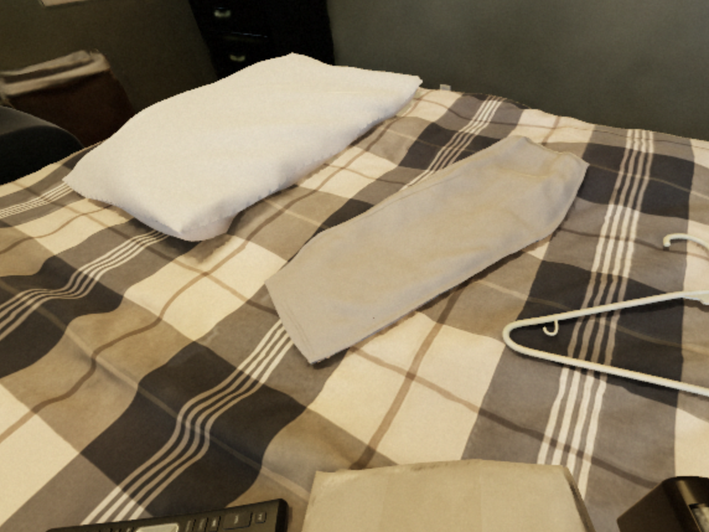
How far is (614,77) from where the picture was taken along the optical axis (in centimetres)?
145.0

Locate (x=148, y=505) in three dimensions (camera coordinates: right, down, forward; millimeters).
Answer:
(-172, 203, 325)

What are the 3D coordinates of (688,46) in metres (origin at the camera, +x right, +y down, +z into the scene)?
(1.331, -0.875, 1.244)

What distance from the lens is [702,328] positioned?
340 millimetres

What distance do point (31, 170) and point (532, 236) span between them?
4.999ft

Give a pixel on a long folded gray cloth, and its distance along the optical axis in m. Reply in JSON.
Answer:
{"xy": [422, 259], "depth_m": 0.455}

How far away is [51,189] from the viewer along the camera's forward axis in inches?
29.99

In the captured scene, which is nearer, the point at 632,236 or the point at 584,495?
the point at 584,495

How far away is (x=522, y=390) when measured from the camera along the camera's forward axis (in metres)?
0.336

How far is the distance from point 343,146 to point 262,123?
15.1 centimetres

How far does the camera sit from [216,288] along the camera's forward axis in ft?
1.617

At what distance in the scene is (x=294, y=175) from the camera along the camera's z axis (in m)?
0.635

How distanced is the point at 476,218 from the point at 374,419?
301 mm

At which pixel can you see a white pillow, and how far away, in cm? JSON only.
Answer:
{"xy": [259, 117], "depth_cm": 67.3}

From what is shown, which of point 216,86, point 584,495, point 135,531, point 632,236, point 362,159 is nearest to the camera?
point 584,495

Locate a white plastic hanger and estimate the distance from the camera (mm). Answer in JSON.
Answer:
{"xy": [705, 295], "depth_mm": 347}

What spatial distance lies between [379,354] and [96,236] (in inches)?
19.64

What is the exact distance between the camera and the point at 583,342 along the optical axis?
358 millimetres

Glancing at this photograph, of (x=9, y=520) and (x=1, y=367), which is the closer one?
(x=9, y=520)

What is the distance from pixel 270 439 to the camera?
331 millimetres
